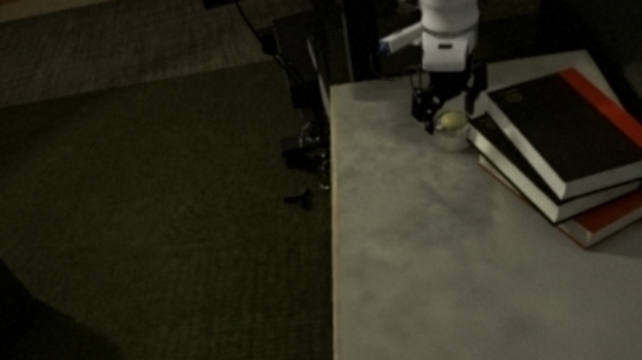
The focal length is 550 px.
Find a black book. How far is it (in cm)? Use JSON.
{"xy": [536, 197], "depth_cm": 85.0}
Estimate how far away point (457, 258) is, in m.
0.869
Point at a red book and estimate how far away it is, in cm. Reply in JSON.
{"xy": [613, 221], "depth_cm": 81.4}
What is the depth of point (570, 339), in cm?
74.2
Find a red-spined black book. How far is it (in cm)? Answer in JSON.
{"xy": [577, 116], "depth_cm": 85.0}
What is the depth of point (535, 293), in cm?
80.0
